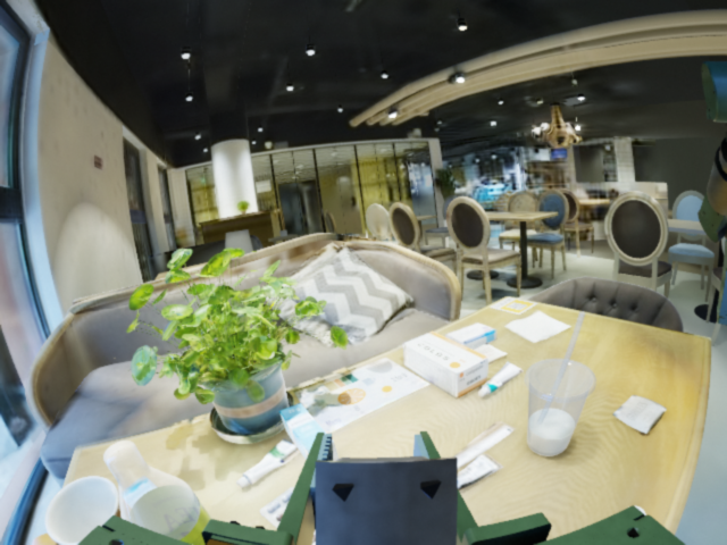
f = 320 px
depth separation the green potted plant at 245,400 to the white printed paper leaflet at 390,380: 143 mm
point 554,329 z distance from camera: 637 mm
point 187,320 range from camera: 347 mm
dist the clear drinking straw at 581,320 to the clear plastic cup at 550,430: 136 mm
the clear drinking straw at 581,320 depth estimate: 294 mm
